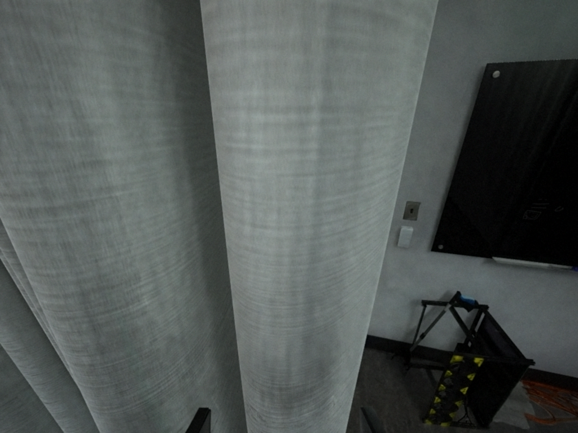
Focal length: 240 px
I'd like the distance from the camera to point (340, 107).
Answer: 3.6 in.
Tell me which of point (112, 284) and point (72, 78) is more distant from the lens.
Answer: Point (112, 284).
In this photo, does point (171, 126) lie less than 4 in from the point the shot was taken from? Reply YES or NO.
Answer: NO.
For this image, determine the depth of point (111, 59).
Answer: 3.9 in.
